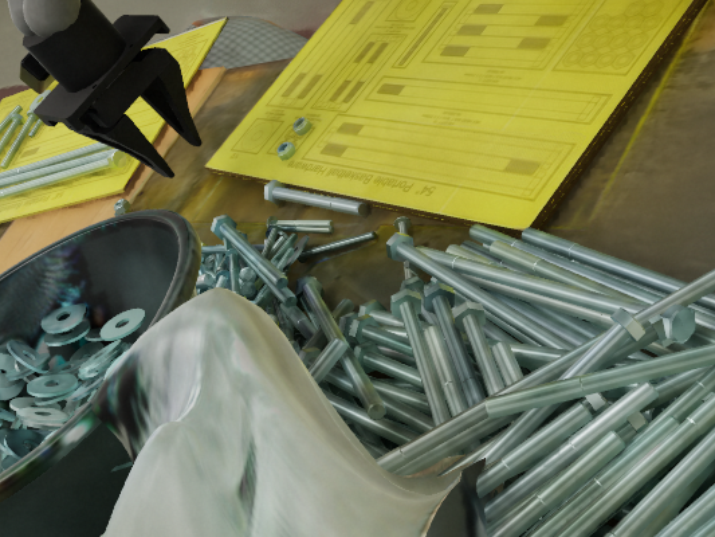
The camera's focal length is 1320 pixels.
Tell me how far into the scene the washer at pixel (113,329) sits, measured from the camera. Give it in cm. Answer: 79.4 centimeters
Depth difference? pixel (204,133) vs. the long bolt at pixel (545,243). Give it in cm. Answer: 39.4 centimeters
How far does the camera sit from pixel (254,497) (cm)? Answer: 53.4 centimeters
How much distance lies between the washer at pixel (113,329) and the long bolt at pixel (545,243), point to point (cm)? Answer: 26.2 centimeters
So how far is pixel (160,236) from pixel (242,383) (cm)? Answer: 22.9 centimeters
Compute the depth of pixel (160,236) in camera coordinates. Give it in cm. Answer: 77.7 centimeters
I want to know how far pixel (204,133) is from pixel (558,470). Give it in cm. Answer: 62.8 centimeters
